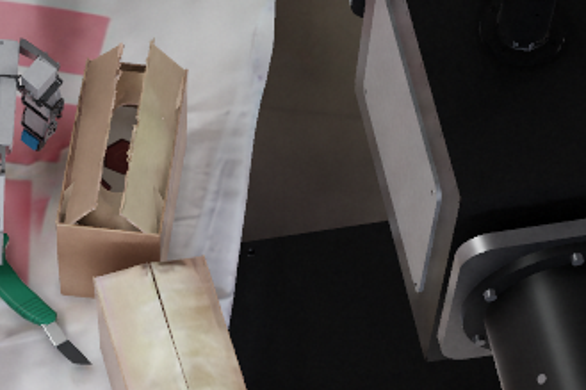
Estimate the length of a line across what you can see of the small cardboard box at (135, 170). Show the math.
True span ≈ 12.5 cm
Edge pixels: (67, 159), (179, 178)
Span in pixels = √((179 − 67)² + (178 − 159)²) = 114 px
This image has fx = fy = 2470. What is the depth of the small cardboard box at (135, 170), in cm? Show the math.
Distance = focal length × true span ÷ span in pixels = 2470 × 12.5 ÷ 114 = 270.8 cm
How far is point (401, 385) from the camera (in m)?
2.72
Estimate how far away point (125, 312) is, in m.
2.48
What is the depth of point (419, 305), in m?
2.22
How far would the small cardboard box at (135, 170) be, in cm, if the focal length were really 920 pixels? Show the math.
Distance = focal length × true span ÷ span in pixels = 920 × 12.5 ÷ 114 = 100.9 cm
